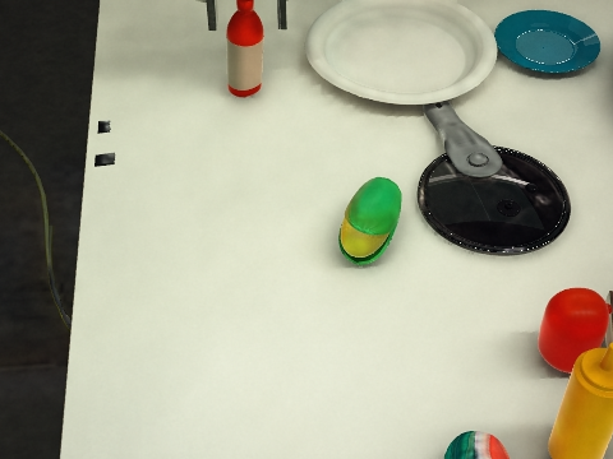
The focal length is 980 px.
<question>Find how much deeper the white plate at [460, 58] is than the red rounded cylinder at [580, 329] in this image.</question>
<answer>Approx. 28.9cm</answer>
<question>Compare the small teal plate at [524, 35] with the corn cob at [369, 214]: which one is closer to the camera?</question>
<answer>The corn cob</answer>
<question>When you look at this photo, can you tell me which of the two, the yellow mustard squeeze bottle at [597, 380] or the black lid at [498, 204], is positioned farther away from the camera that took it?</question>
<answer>The black lid</answer>
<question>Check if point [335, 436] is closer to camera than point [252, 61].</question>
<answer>Yes</answer>
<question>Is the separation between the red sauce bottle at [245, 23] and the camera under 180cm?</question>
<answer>Yes</answer>
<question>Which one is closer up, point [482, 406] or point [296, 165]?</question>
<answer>Point [482, 406]</answer>
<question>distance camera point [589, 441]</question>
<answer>Approx. 59.5cm</answer>
